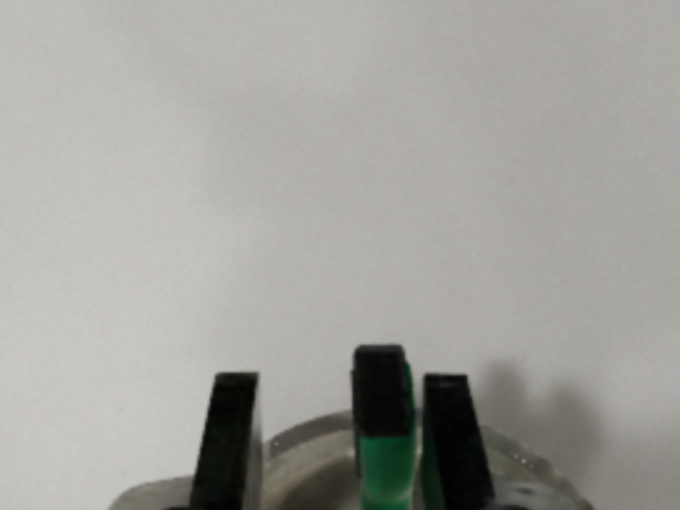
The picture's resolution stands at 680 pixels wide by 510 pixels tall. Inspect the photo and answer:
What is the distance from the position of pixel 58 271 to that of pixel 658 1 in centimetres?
19.5

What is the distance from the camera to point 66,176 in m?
0.299

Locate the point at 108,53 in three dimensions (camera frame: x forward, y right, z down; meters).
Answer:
(0.304, -0.070, -0.061)

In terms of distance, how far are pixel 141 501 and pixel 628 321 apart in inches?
7.21

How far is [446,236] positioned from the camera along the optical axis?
11.57 inches

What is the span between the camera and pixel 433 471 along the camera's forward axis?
0.153 m

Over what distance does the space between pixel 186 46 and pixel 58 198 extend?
0.059 m

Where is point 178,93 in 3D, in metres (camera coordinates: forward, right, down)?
(0.302, -0.048, -0.048)

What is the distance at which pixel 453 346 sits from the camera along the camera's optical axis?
289 mm

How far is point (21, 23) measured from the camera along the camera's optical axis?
0.306m

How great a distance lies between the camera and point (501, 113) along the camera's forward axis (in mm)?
299

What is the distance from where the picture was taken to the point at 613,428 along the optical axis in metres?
0.285

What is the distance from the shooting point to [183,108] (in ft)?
0.987

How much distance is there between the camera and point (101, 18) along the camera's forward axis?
305 mm

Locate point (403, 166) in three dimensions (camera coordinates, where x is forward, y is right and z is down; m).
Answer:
(0.297, 0.019, -0.026)
